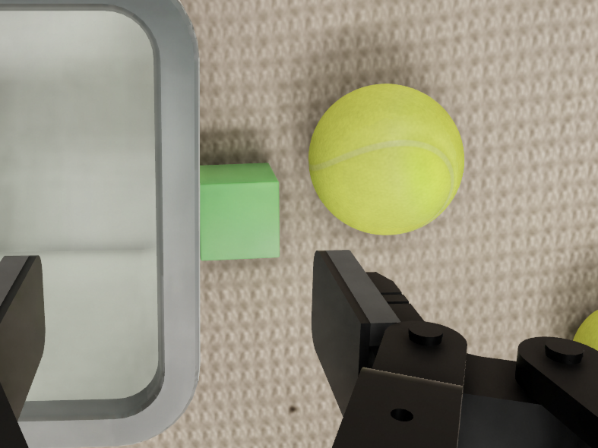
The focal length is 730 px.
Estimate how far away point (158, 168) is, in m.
0.191
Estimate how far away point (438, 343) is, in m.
0.107
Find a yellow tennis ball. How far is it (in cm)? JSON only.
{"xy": [357, 164], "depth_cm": 29.5}
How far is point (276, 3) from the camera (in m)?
0.339
